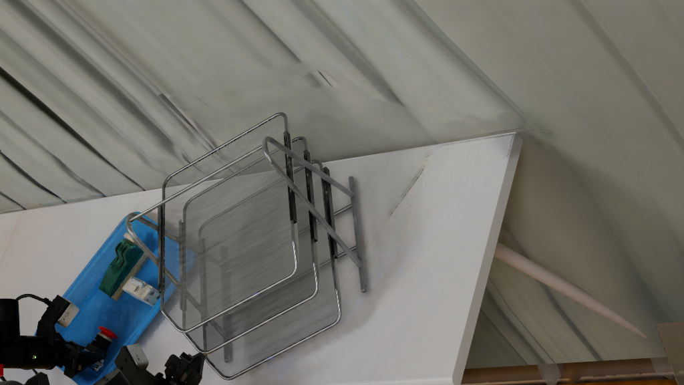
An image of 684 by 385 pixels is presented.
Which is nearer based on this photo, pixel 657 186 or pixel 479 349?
pixel 657 186

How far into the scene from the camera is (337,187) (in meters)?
2.845

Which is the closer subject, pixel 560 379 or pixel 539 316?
pixel 539 316

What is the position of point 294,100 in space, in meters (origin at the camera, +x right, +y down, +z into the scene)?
(-0.079, -0.154, 2.858)

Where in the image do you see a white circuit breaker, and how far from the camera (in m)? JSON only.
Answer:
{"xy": [135, 287], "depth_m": 3.011}

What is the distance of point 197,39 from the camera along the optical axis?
2.777m

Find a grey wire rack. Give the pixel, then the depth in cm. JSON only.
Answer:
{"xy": [270, 195], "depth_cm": 277.9}

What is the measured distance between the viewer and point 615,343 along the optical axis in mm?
3133

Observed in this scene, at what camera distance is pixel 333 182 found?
2832mm

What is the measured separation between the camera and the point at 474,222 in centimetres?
268.2

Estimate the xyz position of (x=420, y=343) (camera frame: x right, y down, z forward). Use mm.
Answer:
(120, 231, 2604)

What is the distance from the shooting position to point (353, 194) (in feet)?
9.432

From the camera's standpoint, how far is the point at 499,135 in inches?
108.67

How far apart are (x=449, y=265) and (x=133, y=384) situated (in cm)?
52.6

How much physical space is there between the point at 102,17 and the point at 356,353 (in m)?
0.695

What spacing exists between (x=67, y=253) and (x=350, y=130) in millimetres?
716

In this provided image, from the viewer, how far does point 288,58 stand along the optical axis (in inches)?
108.42

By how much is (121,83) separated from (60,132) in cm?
25.6

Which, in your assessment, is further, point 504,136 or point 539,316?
point 539,316
